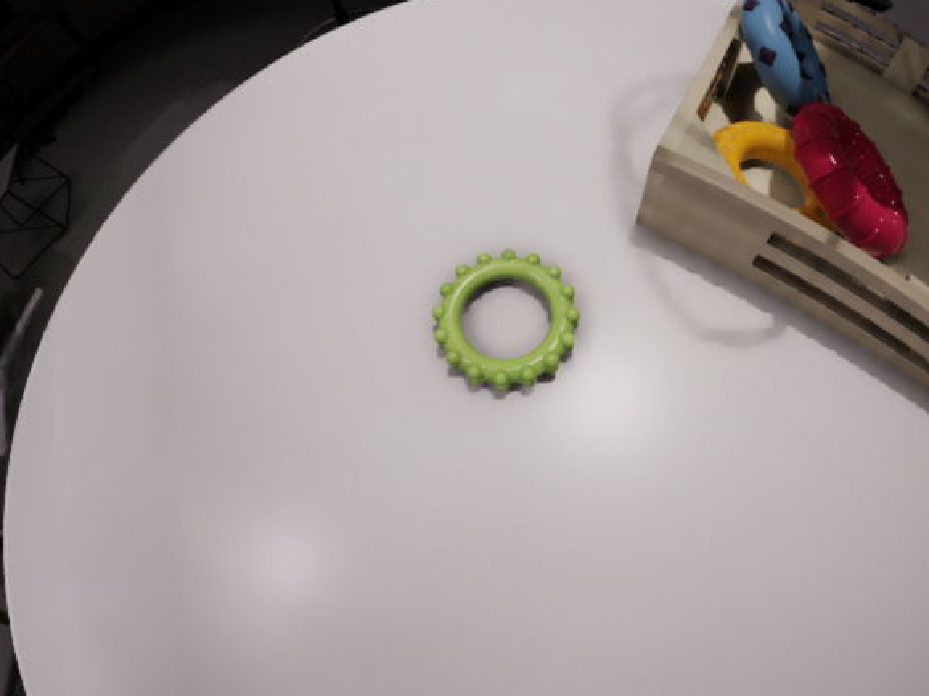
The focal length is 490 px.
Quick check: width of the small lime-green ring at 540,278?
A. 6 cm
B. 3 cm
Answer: A.
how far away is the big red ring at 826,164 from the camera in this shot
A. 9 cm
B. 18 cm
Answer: B.
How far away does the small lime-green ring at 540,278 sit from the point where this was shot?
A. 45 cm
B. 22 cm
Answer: B.
